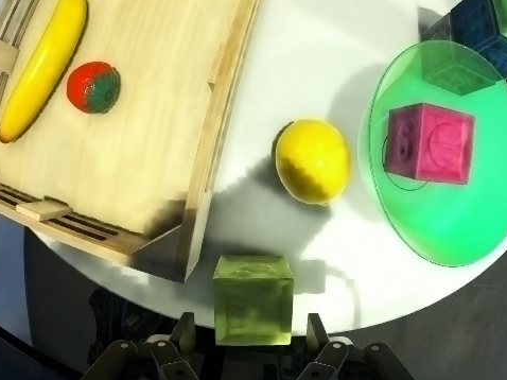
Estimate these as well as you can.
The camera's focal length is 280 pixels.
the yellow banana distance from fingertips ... 272 mm
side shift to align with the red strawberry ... Left by 120 mm
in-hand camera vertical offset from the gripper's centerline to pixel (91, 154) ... Up by 116 mm
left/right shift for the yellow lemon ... Right by 39 mm
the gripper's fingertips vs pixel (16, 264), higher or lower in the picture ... Lower
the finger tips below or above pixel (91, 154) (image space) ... Below
